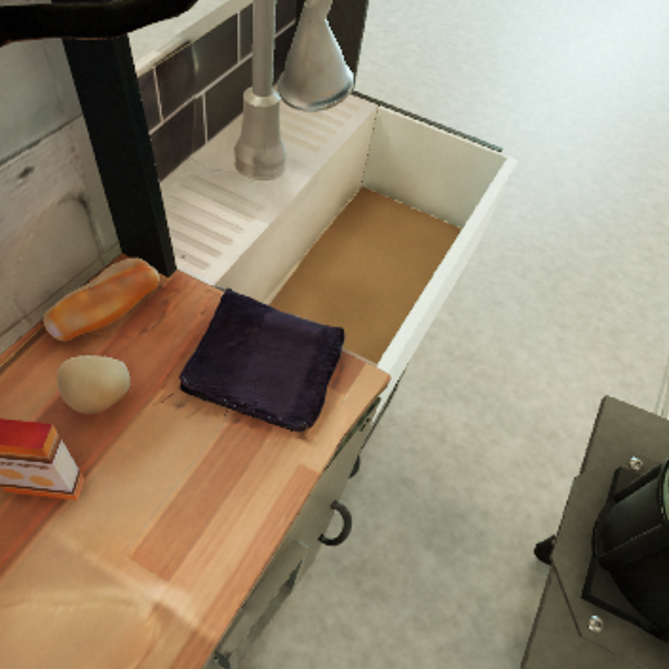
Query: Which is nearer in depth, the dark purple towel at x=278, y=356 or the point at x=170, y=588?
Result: point at x=170, y=588
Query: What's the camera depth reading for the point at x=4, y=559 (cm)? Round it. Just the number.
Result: 28
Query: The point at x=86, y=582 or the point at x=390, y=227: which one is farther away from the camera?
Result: point at x=390, y=227
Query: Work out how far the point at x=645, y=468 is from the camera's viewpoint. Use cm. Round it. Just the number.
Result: 32
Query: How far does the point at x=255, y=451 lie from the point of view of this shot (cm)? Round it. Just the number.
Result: 36
